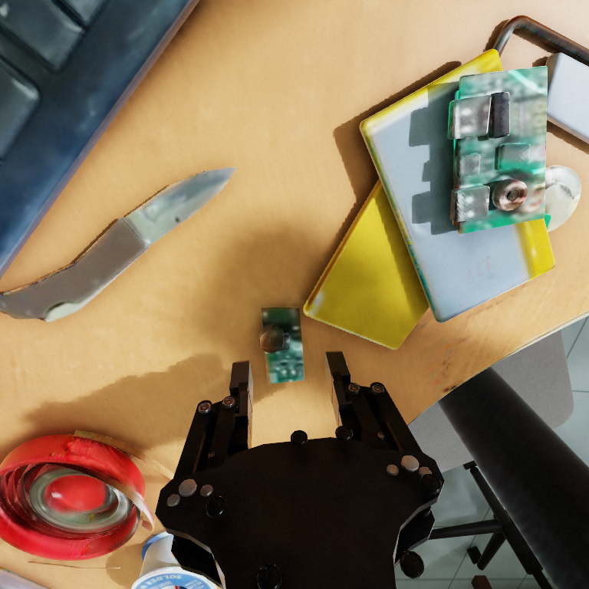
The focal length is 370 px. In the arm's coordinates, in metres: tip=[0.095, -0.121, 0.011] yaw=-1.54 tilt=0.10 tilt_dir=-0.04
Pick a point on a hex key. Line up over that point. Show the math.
Hex key: at (570, 46)
Where the gripper would land: (286, 349)
Offset right in the image ≈ 0.127 m
Offset up in the image ≈ 0.130 m
Image right, in the arm's axes = (cos(yaw), sin(yaw)) = (cos(-1.54), sin(-1.54)) = (0.031, -1.000)
Image up, in the arm's axes = (-sin(yaw), cos(yaw)) = (1.000, 0.031)
Move = offset right · image right + offset up · image up = 0.127 · (0.031, -1.000) + 0.130 · (1.000, 0.031) = (0.134, -0.123) m
Target = tip + move = (0.095, -0.121) + (0.134, -0.123) = (0.229, -0.244) m
Length of the move = √(0.134² + (-0.123)²) = 0.182 m
Lined up to begin with (within 0.02 m)? 0.182 ≥ 0.02, so no
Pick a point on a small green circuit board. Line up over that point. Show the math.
Small green circuit board: at (290, 359)
Where the gripper would land: (286, 349)
Offset right in the image ≈ 0.002 m
Offset up in the image ≈ -0.006 m
Image right, in the arm's axes = (cos(yaw), sin(yaw)) = (cos(-1.54), sin(-1.54)) = (0.031, -1.000)
Image up, in the arm's axes = (-sin(yaw), cos(yaw)) = (1.000, 0.031)
Move = offset right · image right + offset up · image up = 0.002 · (0.031, -1.000) + (-0.006) · (1.000, 0.031) = (-0.006, -0.002) m
Target = tip + move = (0.095, -0.121) + (-0.006, -0.002) = (0.089, -0.123) m
Length of the move = √((-0.006)² + (-0.002)²) = 0.006 m
Lined up to begin with (within 0.02 m)? 0.006 < 0.02, so yes
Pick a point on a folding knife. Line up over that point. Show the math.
Folding knife: at (83, 274)
Where the gripper would land: (286, 349)
Offset right in the image ≈ -0.088 m
Offset up in the image ≈ 0.055 m
Image right, in the arm's axes = (cos(yaw), sin(yaw)) = (cos(-1.54), sin(-1.54)) = (0.031, -1.000)
Image up, in the arm's axes = (-sin(yaw), cos(yaw)) = (1.000, 0.031)
Move = offset right · image right + offset up · image up = -0.088 · (0.031, -1.000) + 0.055 · (1.000, 0.031) = (0.052, 0.090) m
Target = tip + move = (0.095, -0.121) + (0.052, 0.090) = (0.147, -0.031) m
Length of the move = √(0.052² + 0.090²) = 0.104 m
Lined up to begin with (within 0.02 m)? 0.104 ≥ 0.02, so no
